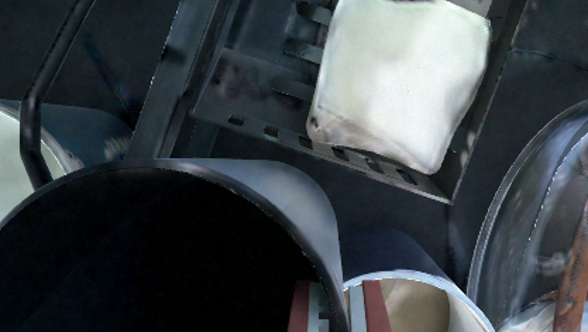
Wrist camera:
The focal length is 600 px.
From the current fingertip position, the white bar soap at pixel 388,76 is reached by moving 1.9 cm to the right, 2.9 cm up and 9.1 cm forward.
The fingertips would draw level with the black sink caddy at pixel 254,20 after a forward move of 10.6 cm.
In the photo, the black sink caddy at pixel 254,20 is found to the left of the gripper.
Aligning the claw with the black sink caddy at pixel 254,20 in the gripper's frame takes 2.8 cm to the left and 4.6 cm up.
